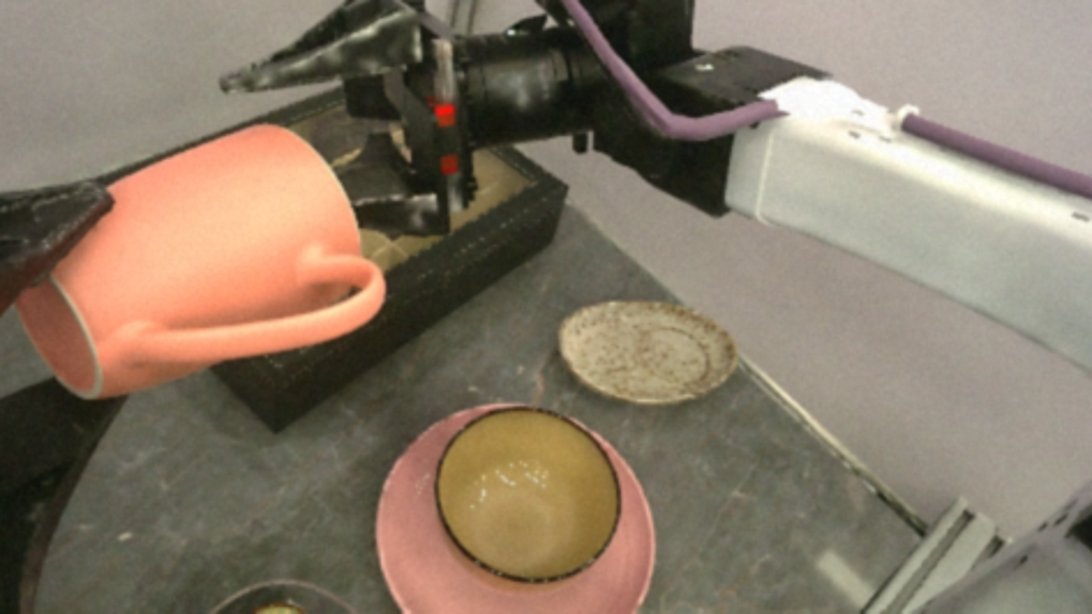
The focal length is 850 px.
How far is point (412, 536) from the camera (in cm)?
60.0
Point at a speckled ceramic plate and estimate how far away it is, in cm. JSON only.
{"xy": [672, 338], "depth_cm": 79.9}
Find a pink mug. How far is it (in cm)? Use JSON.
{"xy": [139, 280], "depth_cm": 28.3}
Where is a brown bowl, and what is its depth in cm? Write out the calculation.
Pixel: (522, 467)
Edge pixels: (527, 406), (527, 594)
Size in pixels = 594 - 406 = 188 px
Actual size ≈ 13.3 cm
Depth = focal length × actual size / size in pixels = 850 × 13.3 / 188 = 60.1 cm
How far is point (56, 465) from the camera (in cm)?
29.0
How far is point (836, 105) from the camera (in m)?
0.358
